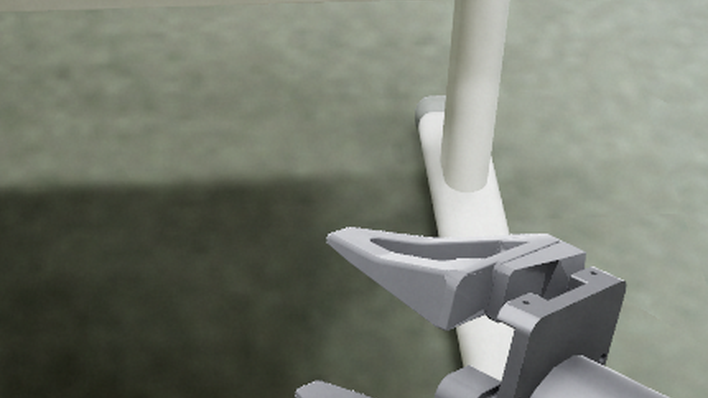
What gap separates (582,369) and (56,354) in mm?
850

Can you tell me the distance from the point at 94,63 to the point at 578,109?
48.5 centimetres

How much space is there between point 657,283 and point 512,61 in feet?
1.070

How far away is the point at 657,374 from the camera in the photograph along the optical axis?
131.6 cm

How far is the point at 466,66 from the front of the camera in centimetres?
132.0

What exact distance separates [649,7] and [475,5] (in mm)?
470

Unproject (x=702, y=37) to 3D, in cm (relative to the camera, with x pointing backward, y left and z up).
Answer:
(-165.4, -36.4, 17.0)

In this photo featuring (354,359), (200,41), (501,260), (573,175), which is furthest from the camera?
(200,41)

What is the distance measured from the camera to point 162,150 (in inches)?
59.00

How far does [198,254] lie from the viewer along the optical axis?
4.596ft

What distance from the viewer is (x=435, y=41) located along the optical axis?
5.359 feet

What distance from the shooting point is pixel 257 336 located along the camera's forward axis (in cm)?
133.3

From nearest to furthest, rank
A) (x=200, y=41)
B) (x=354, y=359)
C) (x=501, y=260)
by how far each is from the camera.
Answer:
1. (x=501, y=260)
2. (x=354, y=359)
3. (x=200, y=41)

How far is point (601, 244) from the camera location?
1.426 meters

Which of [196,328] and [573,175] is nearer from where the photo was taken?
[196,328]

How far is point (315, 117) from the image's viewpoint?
5.053ft

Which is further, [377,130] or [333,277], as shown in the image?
[377,130]

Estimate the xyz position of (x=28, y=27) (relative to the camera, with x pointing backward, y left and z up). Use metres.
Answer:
(-1.630, 0.334, 0.177)

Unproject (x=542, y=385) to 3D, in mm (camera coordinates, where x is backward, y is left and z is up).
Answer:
(-522, -62, -62)

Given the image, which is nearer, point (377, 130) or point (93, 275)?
point (93, 275)

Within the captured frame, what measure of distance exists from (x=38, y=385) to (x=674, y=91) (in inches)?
27.56

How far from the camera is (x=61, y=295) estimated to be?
4.462 ft

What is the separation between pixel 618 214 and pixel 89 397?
1.670 ft
